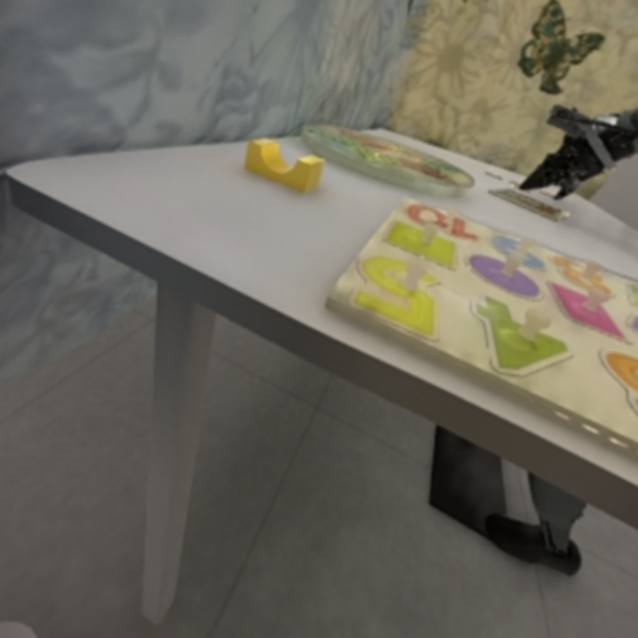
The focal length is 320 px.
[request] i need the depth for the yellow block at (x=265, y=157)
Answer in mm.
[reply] 248 millimeters.
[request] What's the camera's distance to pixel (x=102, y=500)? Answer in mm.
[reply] 782 millimeters.
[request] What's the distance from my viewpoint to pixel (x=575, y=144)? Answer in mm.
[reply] 383 millimeters.
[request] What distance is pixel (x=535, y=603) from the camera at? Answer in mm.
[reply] 841 millimeters.
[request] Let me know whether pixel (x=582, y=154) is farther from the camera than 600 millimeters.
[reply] No.
